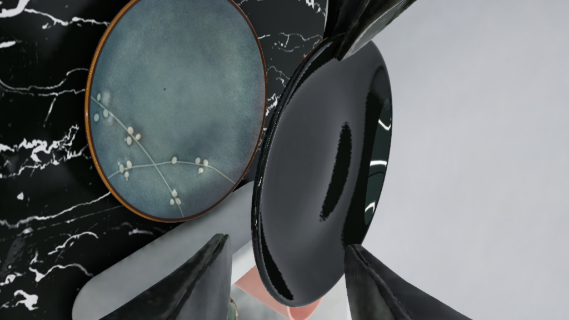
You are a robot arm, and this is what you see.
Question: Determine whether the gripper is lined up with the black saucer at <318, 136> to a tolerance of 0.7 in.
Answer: no

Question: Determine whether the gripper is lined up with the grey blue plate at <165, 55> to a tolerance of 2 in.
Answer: no

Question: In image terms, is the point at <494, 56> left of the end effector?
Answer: no

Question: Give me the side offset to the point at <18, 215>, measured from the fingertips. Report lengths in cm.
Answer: Close to 18.9 cm left.

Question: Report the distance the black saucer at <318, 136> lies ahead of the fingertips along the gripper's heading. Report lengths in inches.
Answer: Looks like 3.6 in.

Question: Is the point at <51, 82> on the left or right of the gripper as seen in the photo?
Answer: left

